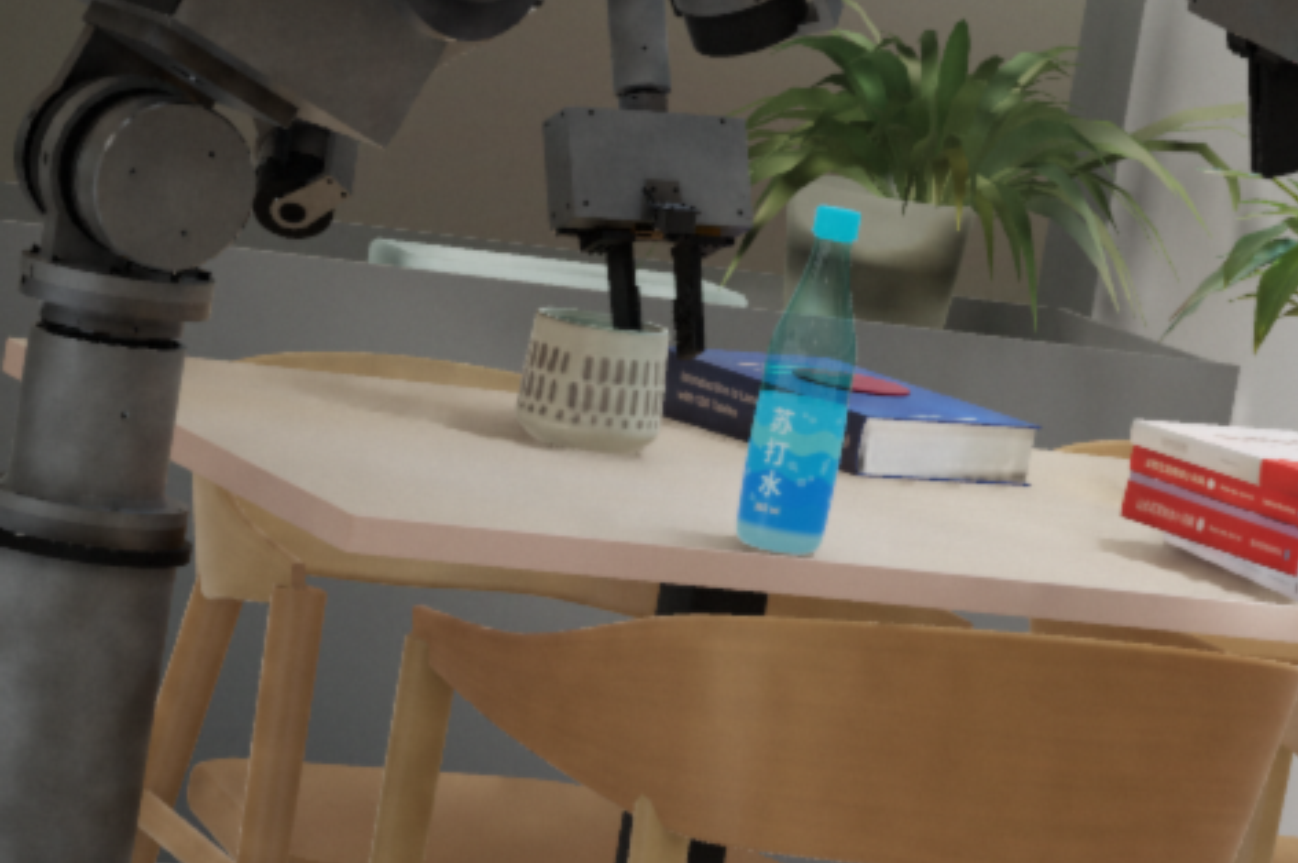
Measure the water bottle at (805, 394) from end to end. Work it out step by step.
Real span ≈ 20.7 cm
Opposite edges: (774, 551), (836, 241)
Span in the image = √((836 − 774)² + (551 − 241)²) = 316 px
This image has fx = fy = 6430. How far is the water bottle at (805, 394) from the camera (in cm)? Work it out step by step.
Distance from the camera = focal length × real span ÷ span in the image = 6430 × 20.7 ÷ 316 = 421.2 cm
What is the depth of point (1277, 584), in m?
4.442
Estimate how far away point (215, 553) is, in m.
4.629
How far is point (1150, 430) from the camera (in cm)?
452.8
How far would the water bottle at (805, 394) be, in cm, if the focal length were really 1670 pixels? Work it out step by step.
Distance from the camera = focal length × real span ÷ span in the image = 1670 × 20.7 ÷ 316 = 109.4 cm
